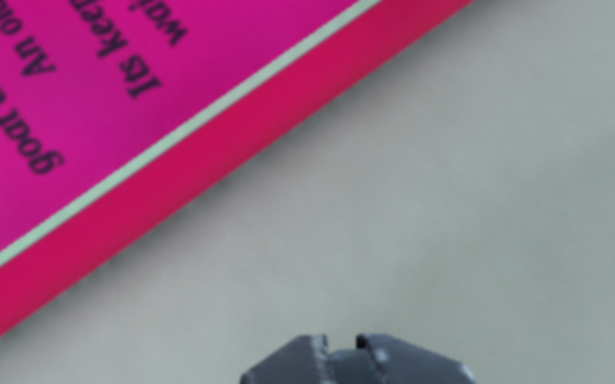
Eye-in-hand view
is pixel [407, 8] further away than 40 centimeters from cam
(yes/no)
no

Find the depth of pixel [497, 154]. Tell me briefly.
From where the picture was taken, pixel [497, 154] is about 17.5 centimeters away.

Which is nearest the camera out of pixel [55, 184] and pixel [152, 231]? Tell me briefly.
Depth-wise, of pixel [55, 184] and pixel [152, 231], the nearer is pixel [55, 184].

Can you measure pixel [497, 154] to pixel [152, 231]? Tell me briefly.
Straight-line distance, pixel [497, 154] to pixel [152, 231]: 6.0 centimeters.

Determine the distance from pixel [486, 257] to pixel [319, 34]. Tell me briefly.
The estimated distance from pixel [319, 34] to pixel [486, 257] is 4.6 centimeters.

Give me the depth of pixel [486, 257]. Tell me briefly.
From the viewpoint of this photo, pixel [486, 257] is 16.9 centimeters away.

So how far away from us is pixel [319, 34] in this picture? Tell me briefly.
The range from the camera to pixel [319, 34] is 16.0 centimeters.

